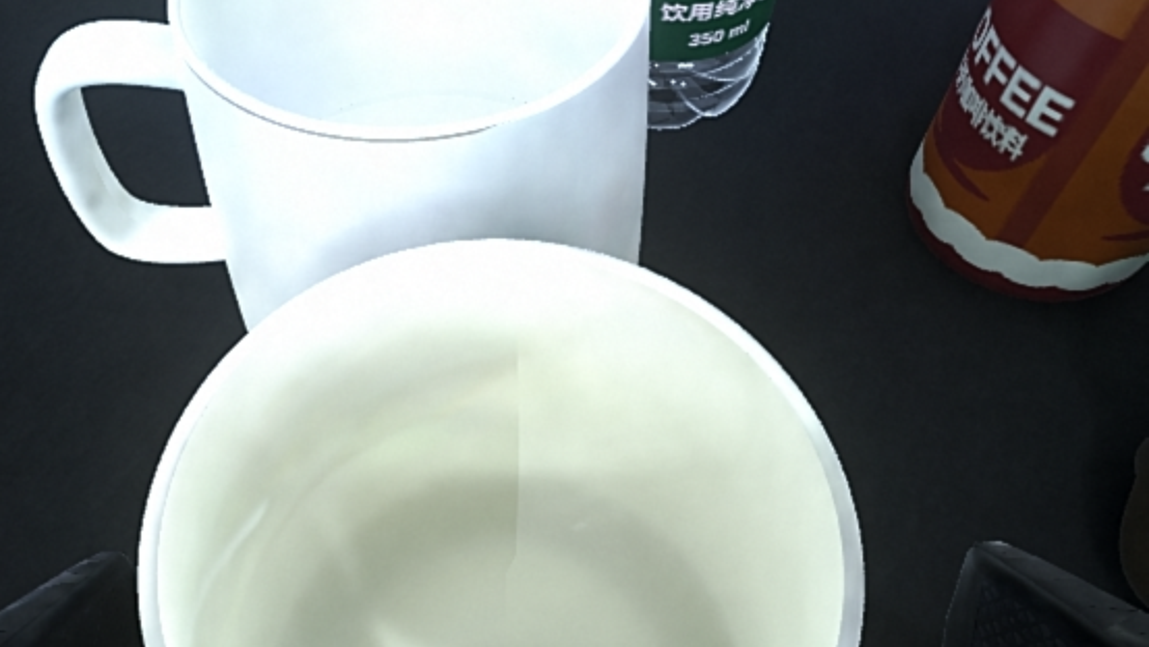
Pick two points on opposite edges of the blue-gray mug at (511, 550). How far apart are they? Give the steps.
Real size ≈ 7.9 cm
Edges: (139, 550), (862, 550)
Apparent size = 862 - 139 = 723 px
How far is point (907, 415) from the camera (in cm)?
21.2
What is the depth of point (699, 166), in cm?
25.8
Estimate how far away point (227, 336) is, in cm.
22.8
